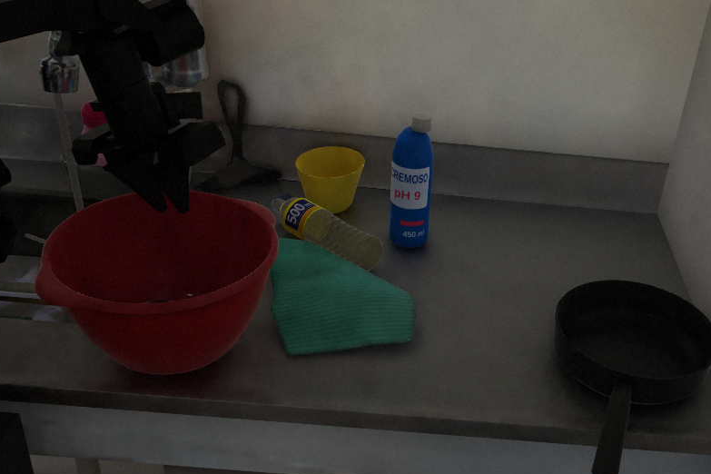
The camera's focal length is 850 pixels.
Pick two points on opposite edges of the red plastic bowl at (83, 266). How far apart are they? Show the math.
Physical size ≈ 25.0 cm
Edge pixels: (41, 256), (260, 299)
Apparent size = √((260 − 41)² + (299 − 256)²) = 223 px
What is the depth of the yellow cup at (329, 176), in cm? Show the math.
Physical size ≈ 10.3 cm
Edge pixels: (296, 166), (356, 185)
Apparent size = √((356 − 296)² + (185 − 166)²) = 63 px
Distance = focal length × physical size / apparent size = 850 × 10.3 / 63 = 139.0 cm
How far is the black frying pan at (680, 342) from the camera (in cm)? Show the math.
Physical size ≈ 18.4 cm
Edge pixels: (555, 313), (657, 404)
Apparent size = √((657 − 555)² + (404 − 313)²) = 137 px
Distance = focal length × physical size / apparent size = 850 × 18.4 / 137 = 114.2 cm
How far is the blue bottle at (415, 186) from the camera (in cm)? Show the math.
Physical size ≈ 6.1 cm
Edge pixels: (391, 185), (431, 188)
Apparent size = √((431 − 391)² + (188 − 185)²) = 40 px
Distance = focal length × physical size / apparent size = 850 × 6.1 / 40 = 129.6 cm
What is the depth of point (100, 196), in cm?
136.8
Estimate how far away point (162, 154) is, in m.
0.890
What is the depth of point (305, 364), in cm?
108.2
